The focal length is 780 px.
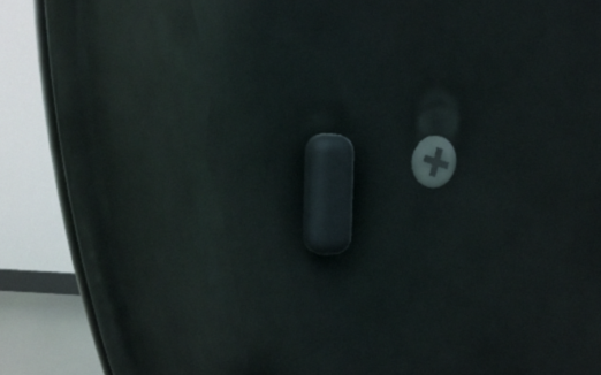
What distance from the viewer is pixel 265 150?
101 millimetres

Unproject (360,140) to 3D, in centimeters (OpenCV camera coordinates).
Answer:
(0.8, -0.6, 10.5)

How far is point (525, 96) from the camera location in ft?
0.375

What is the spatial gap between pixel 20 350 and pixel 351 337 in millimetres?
1300

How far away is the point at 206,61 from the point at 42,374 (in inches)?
47.03

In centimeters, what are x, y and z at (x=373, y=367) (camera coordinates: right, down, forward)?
(1.0, 2.5, 11.0)

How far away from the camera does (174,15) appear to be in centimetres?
10.0

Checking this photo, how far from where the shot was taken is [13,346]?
1.308 metres

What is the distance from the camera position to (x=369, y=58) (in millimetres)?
104

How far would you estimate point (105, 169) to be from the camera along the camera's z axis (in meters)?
0.117

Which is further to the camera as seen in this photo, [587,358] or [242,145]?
[587,358]

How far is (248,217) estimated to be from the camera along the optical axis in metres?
0.102

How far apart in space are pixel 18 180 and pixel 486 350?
1635 millimetres

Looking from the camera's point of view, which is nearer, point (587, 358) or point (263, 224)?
point (263, 224)

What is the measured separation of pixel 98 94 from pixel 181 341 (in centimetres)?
3.8

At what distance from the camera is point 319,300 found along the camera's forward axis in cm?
10.6

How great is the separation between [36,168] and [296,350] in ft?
5.305

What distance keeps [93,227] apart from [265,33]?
0.138 ft

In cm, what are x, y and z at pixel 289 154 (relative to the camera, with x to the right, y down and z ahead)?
(-0.1, -0.4, 10.2)

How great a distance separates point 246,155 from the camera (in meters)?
0.100
